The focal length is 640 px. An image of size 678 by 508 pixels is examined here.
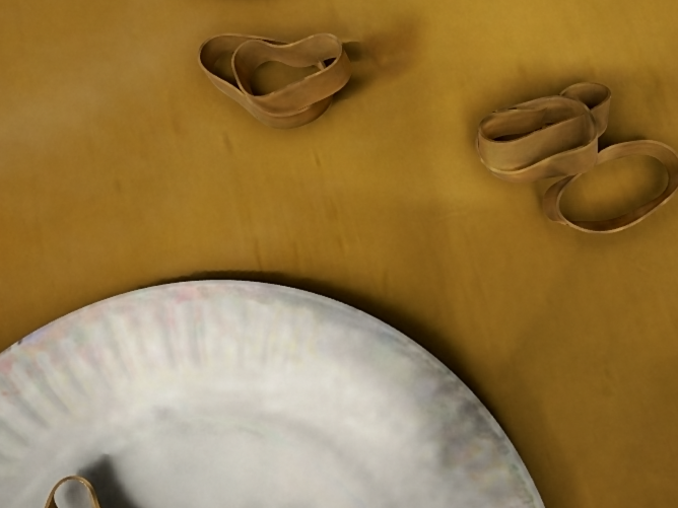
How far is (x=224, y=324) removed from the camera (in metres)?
0.219

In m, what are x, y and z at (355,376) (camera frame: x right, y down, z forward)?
(0.006, 0.041, 0.211)

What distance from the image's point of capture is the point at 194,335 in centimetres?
22.0

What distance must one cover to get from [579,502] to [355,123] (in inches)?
6.26

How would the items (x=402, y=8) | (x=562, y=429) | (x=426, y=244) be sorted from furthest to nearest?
(x=402, y=8) → (x=426, y=244) → (x=562, y=429)

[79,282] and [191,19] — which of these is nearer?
[79,282]

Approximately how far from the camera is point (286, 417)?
21.8cm

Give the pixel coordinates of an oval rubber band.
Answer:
(595, 228)

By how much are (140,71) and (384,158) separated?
104mm

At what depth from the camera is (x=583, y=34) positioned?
250mm

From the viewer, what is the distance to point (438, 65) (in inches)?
9.95

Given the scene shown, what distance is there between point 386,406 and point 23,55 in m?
0.201

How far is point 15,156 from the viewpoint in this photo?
0.852ft

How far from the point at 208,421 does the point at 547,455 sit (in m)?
0.115

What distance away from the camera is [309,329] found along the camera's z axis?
8.44 inches

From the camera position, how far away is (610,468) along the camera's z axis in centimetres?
20.3

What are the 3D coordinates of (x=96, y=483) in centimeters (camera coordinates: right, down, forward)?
(-7.9, 7.6, 21.9)

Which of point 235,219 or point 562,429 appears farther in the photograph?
point 235,219
